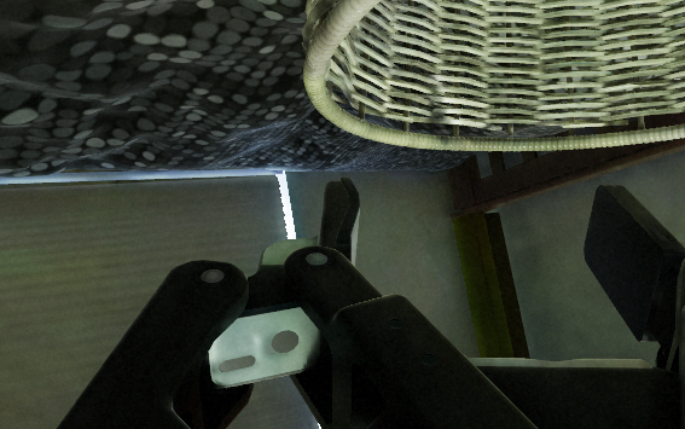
Input: So how far away from us is the point at (285, 114) in this picture?
(1) 452.1 cm
(2) 211.1 cm
(3) 968.3 cm
(4) 98.6 cm
Output: 4
Input: How far into the scene is the wicker basket at (319, 45), counting from the camera?
(1) 41.9 cm
(2) 20.0 cm
Output: 2
Input: Tell me if the point at (112, 141) is beyond 60 cm from the camera.
(1) No
(2) Yes
Output: 2
Input: Can you tell if the point at (639, 371) is closer to the camera than the point at (564, 300)?
(1) No
(2) Yes
Output: 2
Input: I want to know how far the point at (245, 306) is from the camera.
(1) 7.6 cm
(2) 11.6 cm
(3) 17.5 cm
Output: 2
Input: Camera-to-point at (384, 303) range?
(1) 30.1 cm
(2) 10.0 cm
(3) 17.3 cm
(4) 52.3 cm
Output: 2
Input: How far away from the viewer does the point at (619, 409) sit?
(1) 5.4 cm
(2) 8.9 cm
Output: 2
